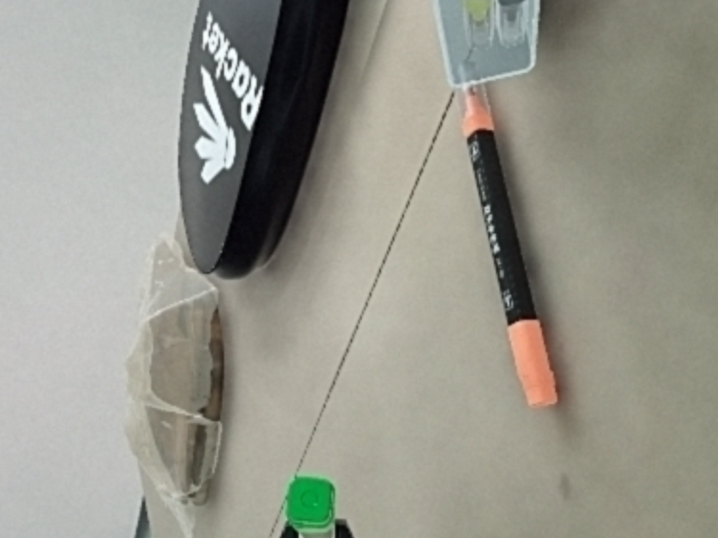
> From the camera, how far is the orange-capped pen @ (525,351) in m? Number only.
0.273
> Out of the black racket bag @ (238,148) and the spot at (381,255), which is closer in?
spot at (381,255)
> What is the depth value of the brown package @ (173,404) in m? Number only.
0.606
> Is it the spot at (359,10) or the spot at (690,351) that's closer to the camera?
spot at (690,351)
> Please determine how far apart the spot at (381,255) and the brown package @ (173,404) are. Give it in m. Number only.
0.302
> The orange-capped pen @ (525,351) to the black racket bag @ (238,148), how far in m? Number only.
0.265
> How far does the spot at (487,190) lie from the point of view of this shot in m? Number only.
0.297
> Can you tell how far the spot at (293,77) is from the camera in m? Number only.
0.431
